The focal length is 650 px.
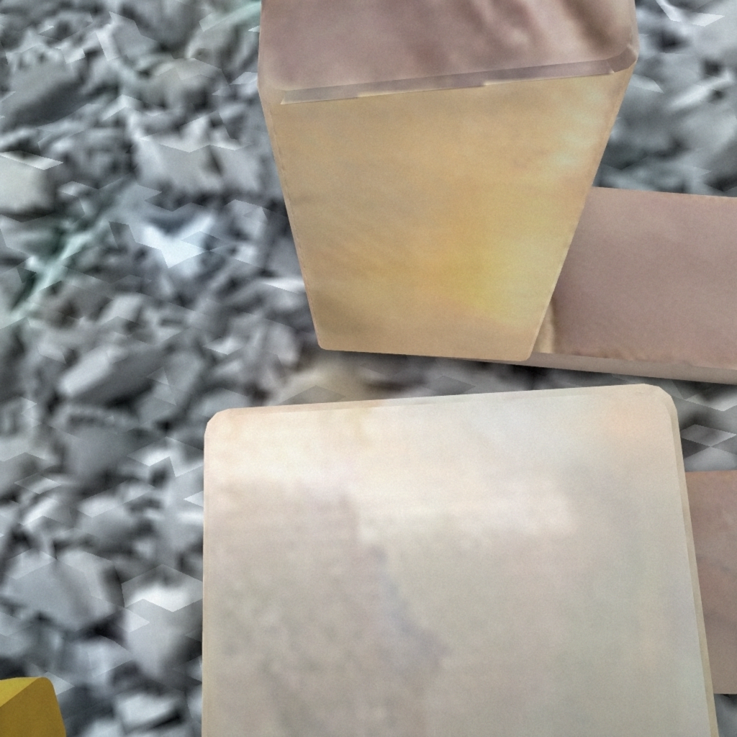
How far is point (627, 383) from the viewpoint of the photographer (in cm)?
18.2

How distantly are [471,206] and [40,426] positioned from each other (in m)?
0.162

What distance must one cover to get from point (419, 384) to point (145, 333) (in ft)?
0.291

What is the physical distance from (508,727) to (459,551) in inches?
0.72

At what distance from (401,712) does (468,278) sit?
0.082m

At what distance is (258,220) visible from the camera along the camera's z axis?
212mm

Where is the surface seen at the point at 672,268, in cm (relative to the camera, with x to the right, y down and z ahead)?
(8.0, -2.6, 17.2)

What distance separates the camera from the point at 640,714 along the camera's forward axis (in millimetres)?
67

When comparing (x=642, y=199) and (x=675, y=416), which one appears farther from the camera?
(x=642, y=199)

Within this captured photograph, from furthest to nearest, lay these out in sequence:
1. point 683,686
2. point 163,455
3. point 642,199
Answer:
point 163,455 > point 642,199 > point 683,686

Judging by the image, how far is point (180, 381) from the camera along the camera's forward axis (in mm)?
202

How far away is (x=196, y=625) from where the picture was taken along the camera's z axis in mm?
186

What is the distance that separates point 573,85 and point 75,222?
193 millimetres

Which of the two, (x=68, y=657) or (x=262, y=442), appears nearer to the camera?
(x=262, y=442)

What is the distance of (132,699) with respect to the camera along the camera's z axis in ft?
0.601

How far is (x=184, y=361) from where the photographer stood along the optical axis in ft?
0.668

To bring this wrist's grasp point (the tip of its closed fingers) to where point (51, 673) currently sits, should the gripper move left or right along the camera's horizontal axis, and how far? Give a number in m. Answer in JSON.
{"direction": "left", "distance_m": 0.095}

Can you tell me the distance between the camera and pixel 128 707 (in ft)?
0.598

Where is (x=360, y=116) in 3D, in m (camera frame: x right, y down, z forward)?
(-0.001, -0.032, 0.084)

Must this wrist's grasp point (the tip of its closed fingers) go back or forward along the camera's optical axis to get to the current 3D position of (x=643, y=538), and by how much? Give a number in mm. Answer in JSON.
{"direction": "back", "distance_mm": 18}

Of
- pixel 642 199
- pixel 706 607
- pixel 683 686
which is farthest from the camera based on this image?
pixel 642 199

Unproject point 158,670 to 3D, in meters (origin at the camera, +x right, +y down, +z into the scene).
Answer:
(-0.059, 0.085, 0.185)

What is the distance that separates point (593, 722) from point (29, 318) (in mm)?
204

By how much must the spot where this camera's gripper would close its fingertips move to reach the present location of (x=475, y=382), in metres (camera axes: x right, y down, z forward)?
(0.027, -0.040, 0.100)

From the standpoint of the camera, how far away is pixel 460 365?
189 millimetres

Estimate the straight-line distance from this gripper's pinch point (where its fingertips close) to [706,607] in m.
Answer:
0.100

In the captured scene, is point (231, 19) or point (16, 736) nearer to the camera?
point (16, 736)
